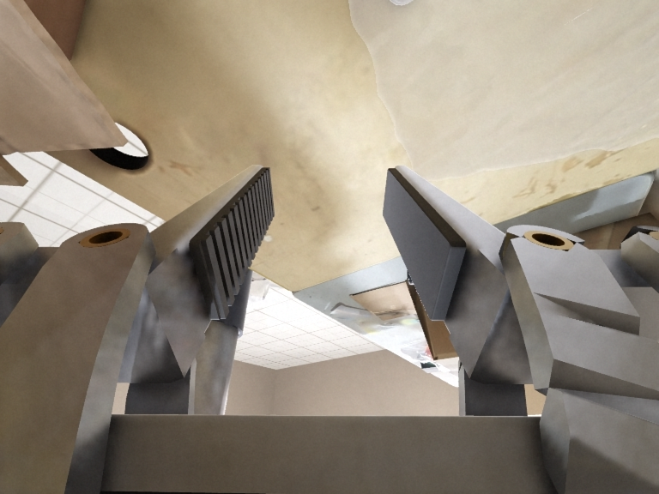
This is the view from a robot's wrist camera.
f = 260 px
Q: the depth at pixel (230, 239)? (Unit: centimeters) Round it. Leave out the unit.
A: 6
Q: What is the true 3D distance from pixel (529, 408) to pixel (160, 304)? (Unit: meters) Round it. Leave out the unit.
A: 1.56
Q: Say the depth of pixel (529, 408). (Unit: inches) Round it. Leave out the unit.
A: 44
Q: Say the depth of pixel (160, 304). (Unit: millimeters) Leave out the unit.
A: 41
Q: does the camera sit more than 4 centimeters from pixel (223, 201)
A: yes
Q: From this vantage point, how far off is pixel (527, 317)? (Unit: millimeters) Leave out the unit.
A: 28
